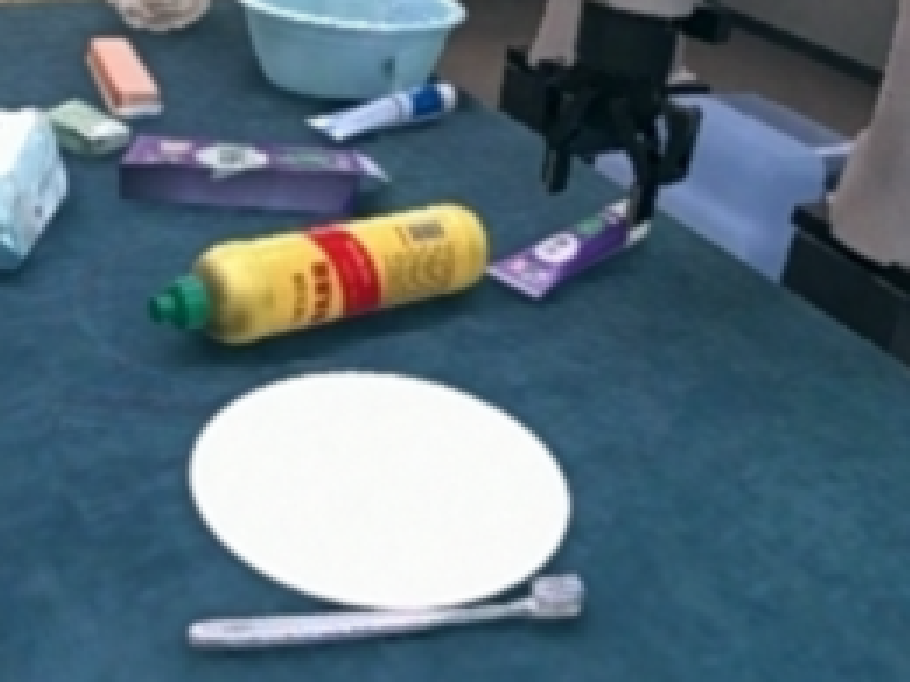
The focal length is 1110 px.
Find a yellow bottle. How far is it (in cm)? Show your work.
Location: (313, 278)
Opposite edges: (332, 227), (349, 314)
Span in the image = √((349 − 332)² + (314 − 227)²) = 89 px
Actual span ≈ 5.7 cm
Distance = focal length × actual span / span in the image = 1110 × 5.7 / 89 = 71.1 cm
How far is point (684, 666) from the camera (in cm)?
49.1
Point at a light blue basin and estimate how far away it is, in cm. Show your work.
Location: (302, 57)
Opposite edges: (249, 28), (443, 43)
Span in the image = √((443 − 249)² + (43 − 28)²) = 195 px
Actual span ≈ 20.7 cm
Distance = focal length × actual span / span in the image = 1110 × 20.7 / 195 = 117.8 cm
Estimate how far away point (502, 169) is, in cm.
104.0
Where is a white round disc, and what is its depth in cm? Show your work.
Location: (358, 473)
Opposite edges: (193, 491), (566, 491)
Span in the image = 566 − 193 = 373 px
Actual span ≈ 20.1 cm
Distance = focal length × actual span / span in the image = 1110 × 20.1 / 373 = 59.8 cm
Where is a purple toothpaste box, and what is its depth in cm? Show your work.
Location: (267, 183)
Opposite edges: (119, 166), (391, 184)
Span in the image = √((391 − 119)² + (184 − 166)²) = 273 px
Actual span ≈ 22.9 cm
Distance = focal length × actual span / span in the image = 1110 × 22.9 / 273 = 93.1 cm
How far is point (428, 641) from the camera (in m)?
0.49
